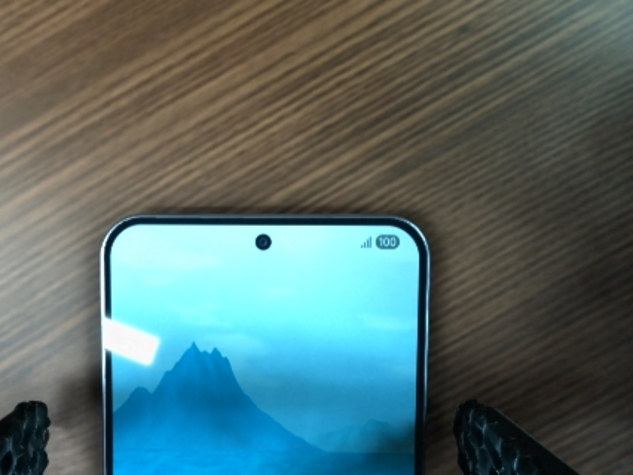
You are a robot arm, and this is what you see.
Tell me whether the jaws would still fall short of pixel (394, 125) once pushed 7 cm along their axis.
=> Nope
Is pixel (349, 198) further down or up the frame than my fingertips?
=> Up
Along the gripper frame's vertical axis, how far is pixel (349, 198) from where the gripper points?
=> Up: 4.1 cm
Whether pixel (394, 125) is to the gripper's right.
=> Yep
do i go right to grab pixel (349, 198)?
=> Yep
